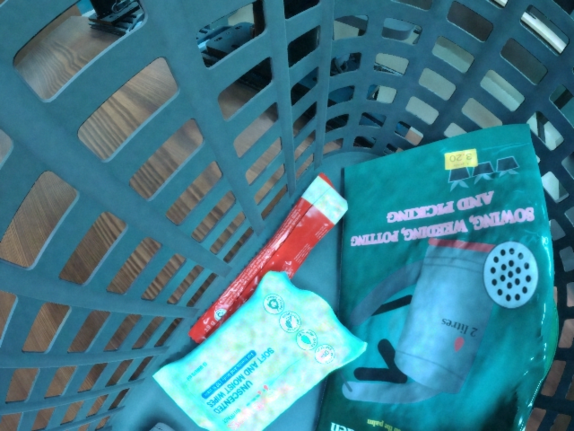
Q1. What's the depth to point (216, 186)?
A1. 3.8 inches

Q2. Quick check: how far is point (141, 118) from the wet wipes packet located at (285, 339)?
A2. 11.4 inches

Q3. Which one is farther, camera-wise: the wet wipes packet located at (285, 339) or the grey plastic basket located at (162, 27)?
A3. the wet wipes packet

Q4. How far is point (143, 353) from me, looking through this camera?
A4. 4.5 inches

Q5. Need depth of point (187, 340) from the camera.
A5. 6.1 inches

Q6. depth from camera for point (441, 145)
A6. 5.2 inches

